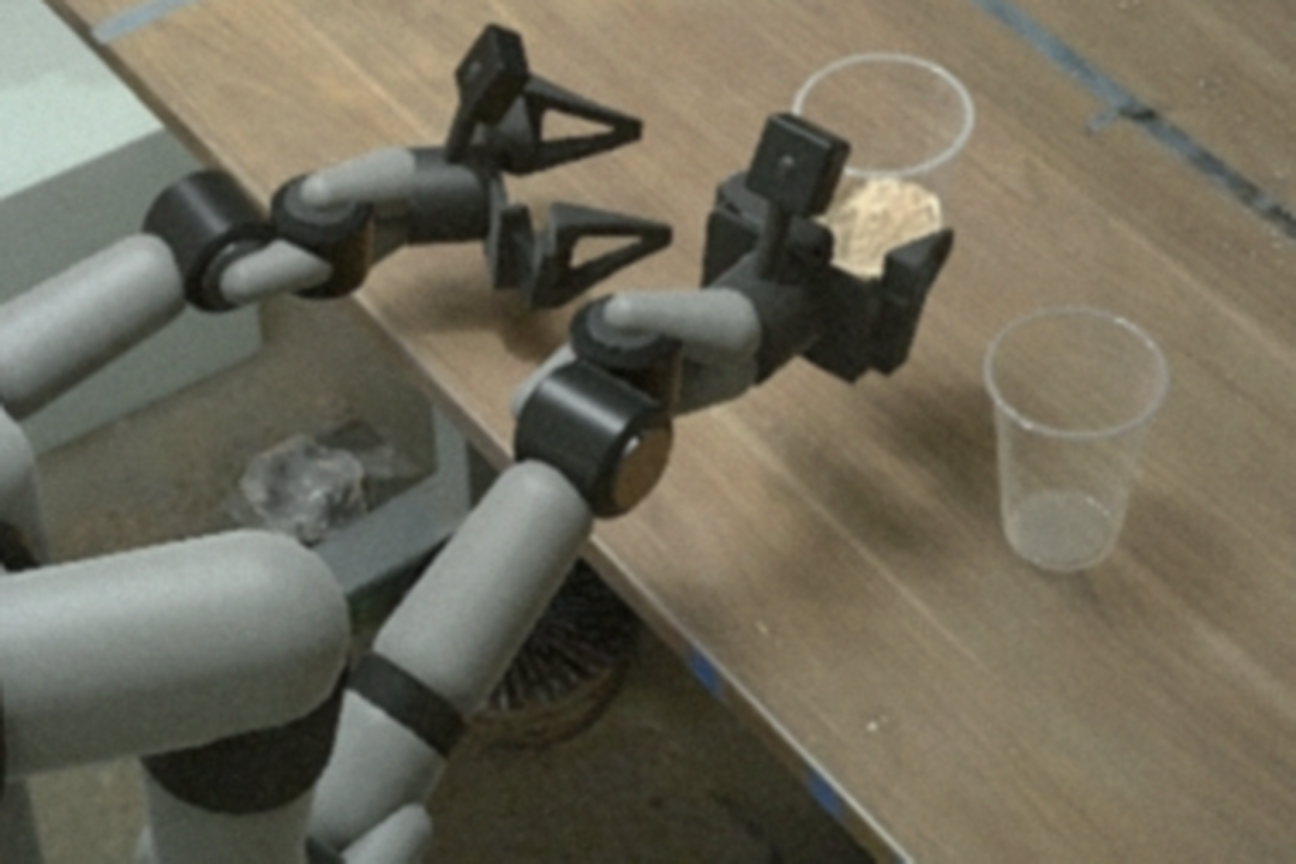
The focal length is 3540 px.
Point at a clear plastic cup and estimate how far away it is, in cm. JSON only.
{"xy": [1081, 416], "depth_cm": 190.8}
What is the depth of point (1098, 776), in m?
1.801
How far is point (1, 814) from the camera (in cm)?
160.6
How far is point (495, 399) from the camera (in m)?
2.017
